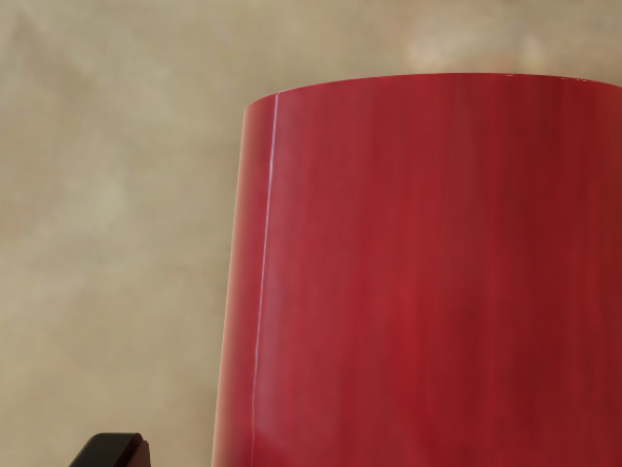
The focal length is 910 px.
How big is the gap between the gripper tips and the point at 42,43 (centimeters)? Leave out the unit.
Answer:
12.9
How big is the gap between the gripper tips and the point at 96,128 (centimeters)? Leave out the unit.
Answer:
11.0
